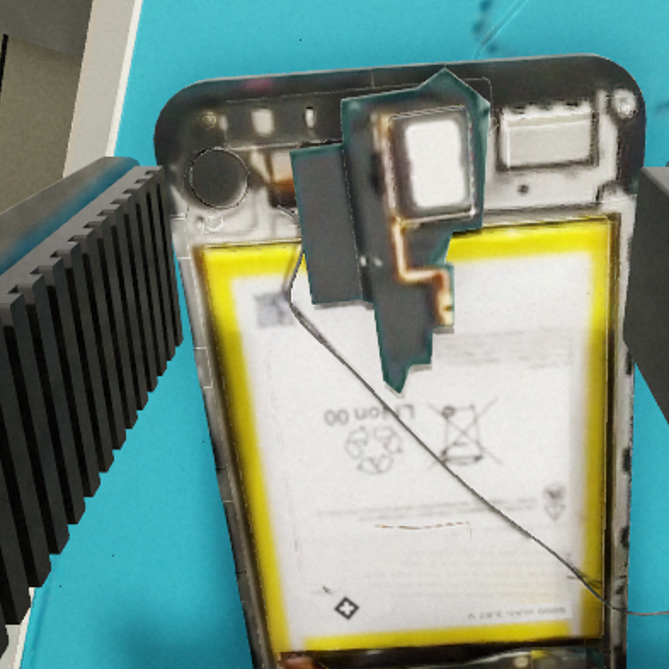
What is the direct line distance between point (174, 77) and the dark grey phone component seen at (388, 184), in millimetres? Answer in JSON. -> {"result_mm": 36}
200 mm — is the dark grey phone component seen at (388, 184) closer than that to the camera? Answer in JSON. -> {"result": true}
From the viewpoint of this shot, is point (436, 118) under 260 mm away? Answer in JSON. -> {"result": true}
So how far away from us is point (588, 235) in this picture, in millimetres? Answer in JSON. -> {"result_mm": 145}
